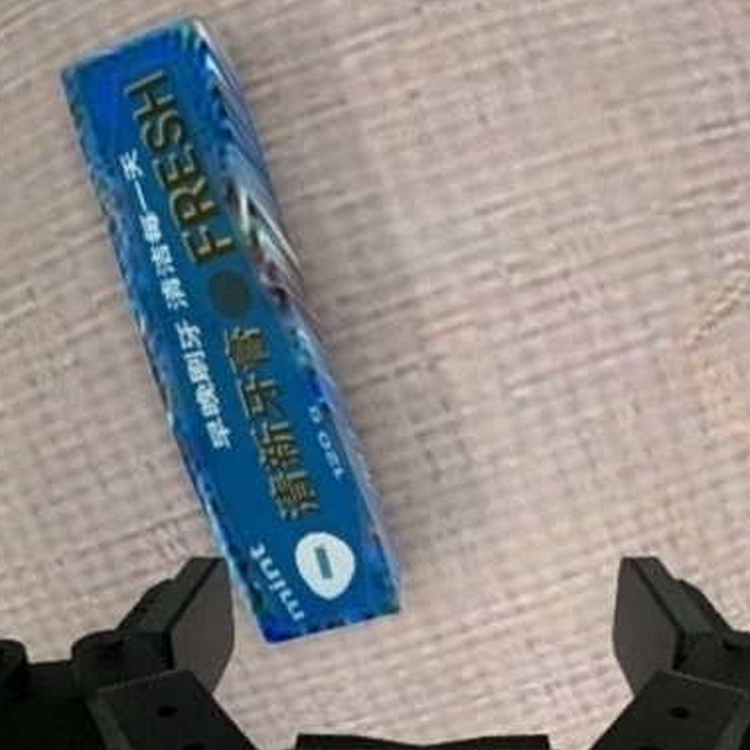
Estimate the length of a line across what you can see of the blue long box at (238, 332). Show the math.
Real size: about 5.8 cm
Opposite edges: (150, 362), (312, 307)
Size in pixels = sqrt((312 - 150)^2 + (362 - 307)^2) = 171 px
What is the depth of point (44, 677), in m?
0.106
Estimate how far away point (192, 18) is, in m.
0.206
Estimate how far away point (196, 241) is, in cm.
22.6
